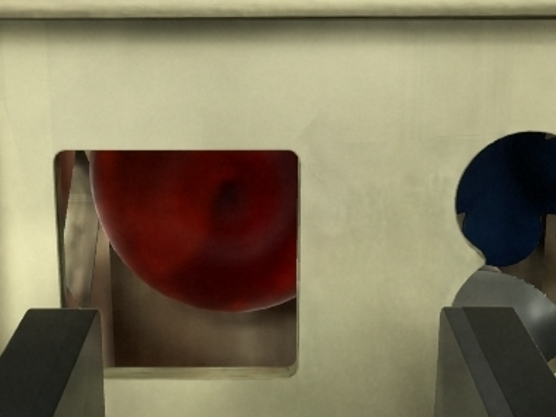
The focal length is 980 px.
Work out which of the surface at <373, 373> and the surface at <158, 196> is closer to the camera. -> The surface at <373, 373>.
The surface at <402, 138> or the surface at <531, 212>, which one's closer? -> The surface at <402, 138>.
For this image, determine the depth of the surface at <284, 202>. [inches] -> Approx. 7.7 inches.
Quick check: how far is the surface at <373, 373> from the surface at <284, 202>, in inches? -> Approx. 2.2 inches.
Camera-to-surface at <104, 206> range, in inches? -> Approx. 8.0 inches.
